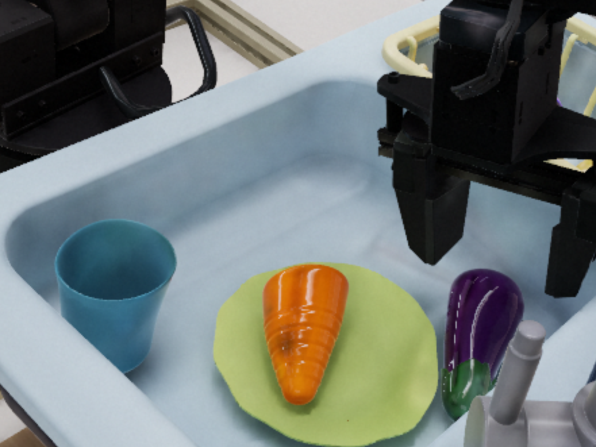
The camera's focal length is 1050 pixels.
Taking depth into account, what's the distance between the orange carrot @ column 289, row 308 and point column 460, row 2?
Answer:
Looks like 4.8 inches.
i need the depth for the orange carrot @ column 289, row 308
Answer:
The orange carrot @ column 289, row 308 sits about 14.5 inches away.
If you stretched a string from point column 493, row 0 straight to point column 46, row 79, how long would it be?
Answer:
Somewhere around 9.3 inches.
